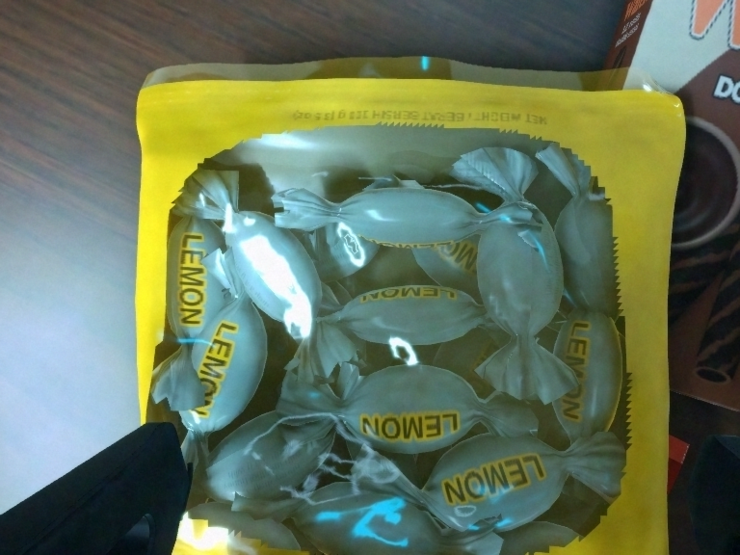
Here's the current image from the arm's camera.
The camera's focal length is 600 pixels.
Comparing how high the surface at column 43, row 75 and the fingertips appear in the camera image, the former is higher.
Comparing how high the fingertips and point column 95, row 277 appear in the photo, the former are lower.
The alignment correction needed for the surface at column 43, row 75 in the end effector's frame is 10.0 cm to the left and 3.9 cm up.
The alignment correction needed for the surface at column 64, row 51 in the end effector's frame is 9.5 cm to the left and 4.4 cm up.
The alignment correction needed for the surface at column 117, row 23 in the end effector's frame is 8.1 cm to the left and 5.1 cm up.
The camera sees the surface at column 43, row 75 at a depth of 15.6 cm.
